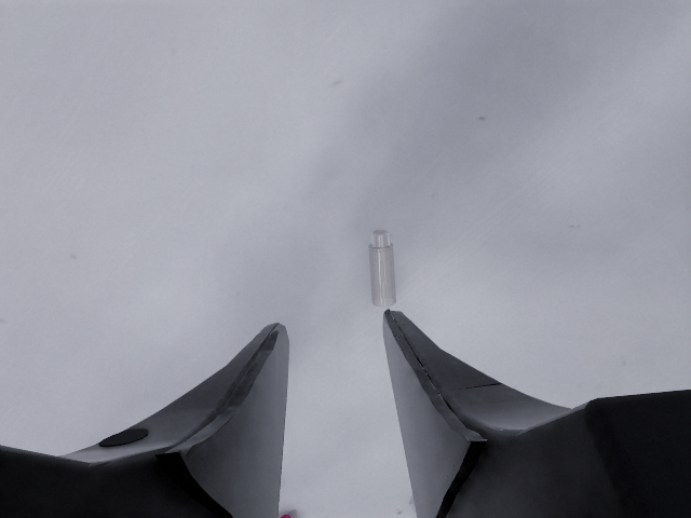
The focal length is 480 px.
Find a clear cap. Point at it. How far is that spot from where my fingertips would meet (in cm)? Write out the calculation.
Where the fingertips would meet: pixel (333, 310), depth ≈ 14.3 cm
Clear cap: pixel (380, 269), depth ≈ 18.9 cm
Forward = object depth - fingertip depth = 18.9 - 14.3 = 4.6 cm
Right of the fingertips ≈ 1.7 cm
Down from the fingertips ≈ -1.1 cm
Total distance = √(forward² + right² + down²) = √(4.6² + 1.7² + (-1.1)²) = 5.0 cm
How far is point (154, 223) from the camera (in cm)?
20.0
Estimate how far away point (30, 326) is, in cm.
22.1
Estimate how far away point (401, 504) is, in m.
0.243
